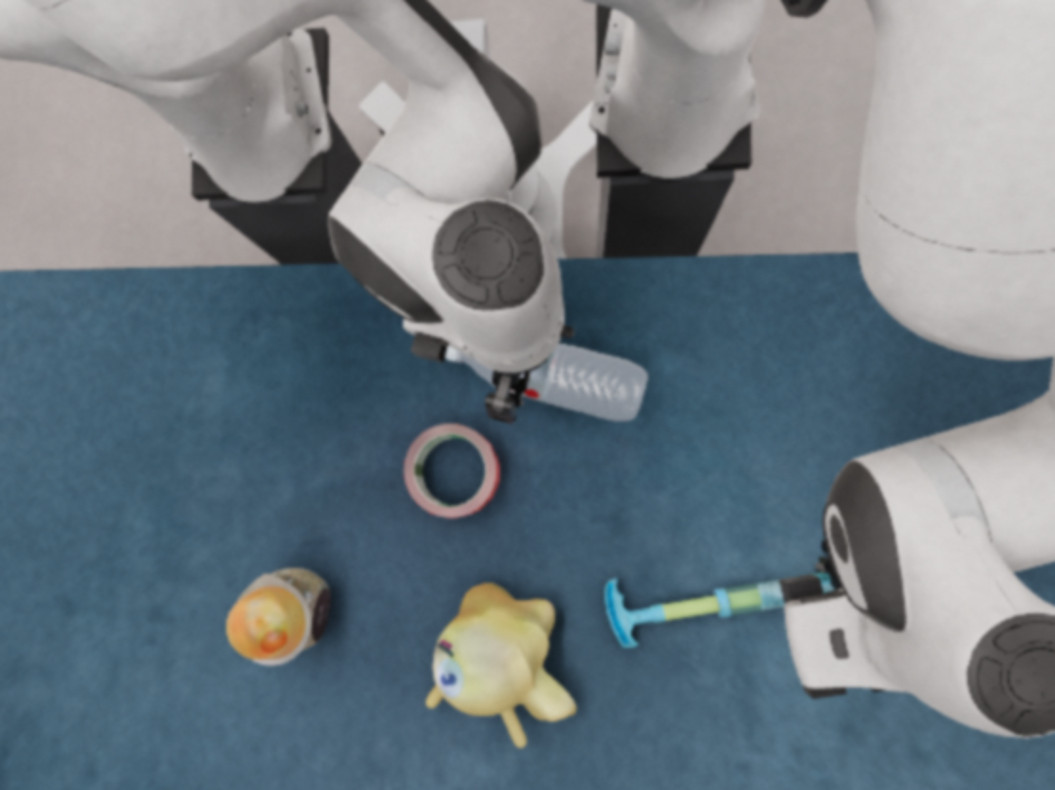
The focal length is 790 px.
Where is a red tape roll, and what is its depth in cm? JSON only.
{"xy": [417, 454], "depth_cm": 88.8}
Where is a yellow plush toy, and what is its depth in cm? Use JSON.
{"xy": [495, 644], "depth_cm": 81.1}
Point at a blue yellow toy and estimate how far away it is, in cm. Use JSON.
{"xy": [763, 591], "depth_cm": 83.7}
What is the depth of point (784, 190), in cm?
158.7
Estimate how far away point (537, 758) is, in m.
0.89
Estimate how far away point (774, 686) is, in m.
0.85
